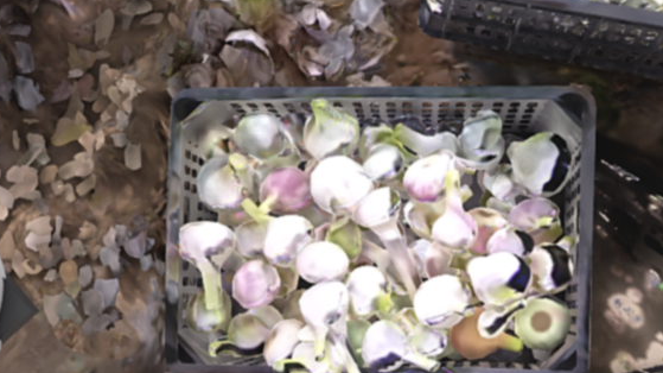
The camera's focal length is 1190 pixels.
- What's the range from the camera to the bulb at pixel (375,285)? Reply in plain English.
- The bulb at pixel (375,285) lies at roughly 1.17 m from the camera.
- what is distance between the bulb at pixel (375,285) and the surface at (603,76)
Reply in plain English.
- From the bulb at pixel (375,285) to the surface at (603,76) it is 0.43 m.
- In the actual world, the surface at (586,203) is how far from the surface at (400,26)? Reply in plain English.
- The distance of the surface at (586,203) from the surface at (400,26) is about 0.38 m.
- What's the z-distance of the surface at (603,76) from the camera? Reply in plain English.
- The depth at the surface at (603,76) is 1.41 m.
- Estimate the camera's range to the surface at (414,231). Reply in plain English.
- Looking through the camera, the surface at (414,231) is about 1.24 m away.
